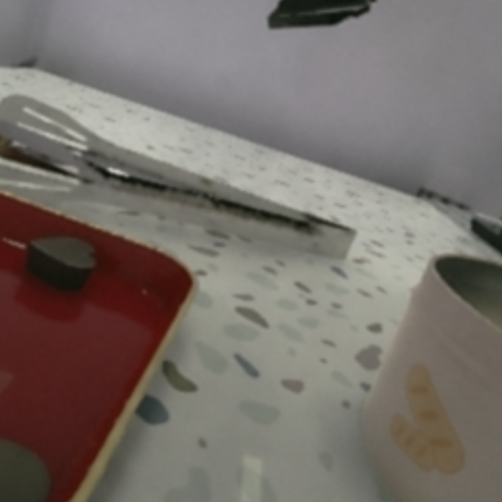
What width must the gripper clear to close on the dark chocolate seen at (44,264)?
0.028 meters
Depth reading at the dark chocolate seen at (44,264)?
0.211 meters
